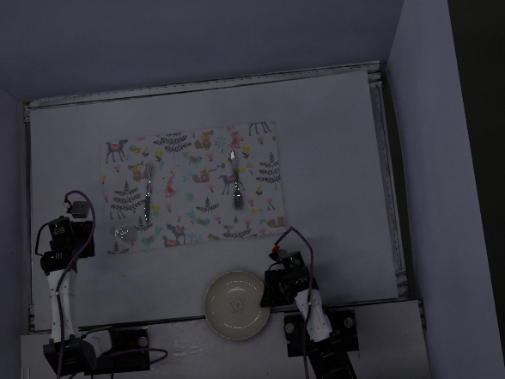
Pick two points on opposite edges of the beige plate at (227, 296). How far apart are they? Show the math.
Real span ≈ 19.7 cm
Edges: (227, 272), (244, 338)
Span in pixels = √((244 − 227)² + (338 − 272)²) = 68 px
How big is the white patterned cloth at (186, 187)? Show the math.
Real span ≈ 55.2 cm
Edges: (104, 198), (279, 176)
Span in pixels = √((279 − 104)² + (198 − 176)²) = 176 px
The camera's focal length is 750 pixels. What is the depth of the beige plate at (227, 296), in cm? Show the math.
Distance from the camera = focal length × real span / span in pixels = 750 × 19.7 / 68 = 217.3 cm
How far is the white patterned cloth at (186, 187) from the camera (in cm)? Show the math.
Distance from the camera = focal length × real span / span in pixels = 750 × 55.2 / 176 = 235.2 cm
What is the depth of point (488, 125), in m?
3.032
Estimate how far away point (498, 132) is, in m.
3.021
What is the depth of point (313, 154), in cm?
230.3
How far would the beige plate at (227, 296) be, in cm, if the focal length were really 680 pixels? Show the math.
Distance from the camera = focal length × real span / span in pixels = 680 × 19.7 / 68 = 197.0 cm
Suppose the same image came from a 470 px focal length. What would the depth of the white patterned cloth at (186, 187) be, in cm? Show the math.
Distance from the camera = focal length × real span / span in pixels = 470 × 55.2 / 176 = 147.4 cm
